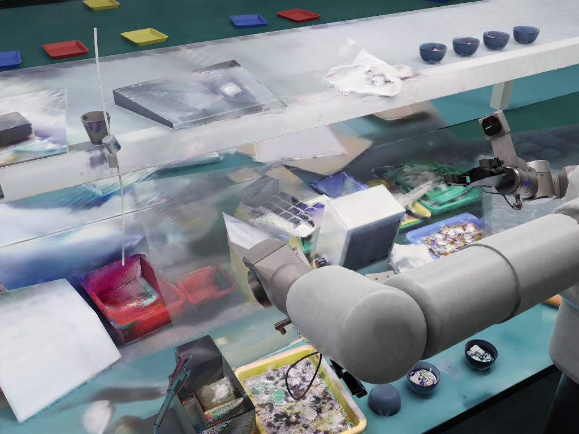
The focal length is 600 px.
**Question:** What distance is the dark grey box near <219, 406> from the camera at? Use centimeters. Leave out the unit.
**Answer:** 94.5

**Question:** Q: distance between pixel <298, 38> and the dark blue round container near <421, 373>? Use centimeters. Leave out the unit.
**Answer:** 87.0

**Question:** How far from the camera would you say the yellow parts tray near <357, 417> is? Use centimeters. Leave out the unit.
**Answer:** 103.7

